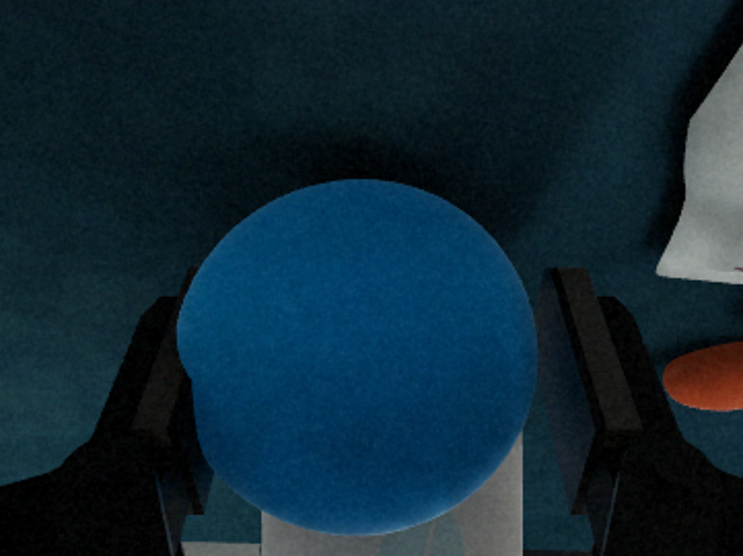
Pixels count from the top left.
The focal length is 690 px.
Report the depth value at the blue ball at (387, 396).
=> 9 cm
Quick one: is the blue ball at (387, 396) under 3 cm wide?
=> nope
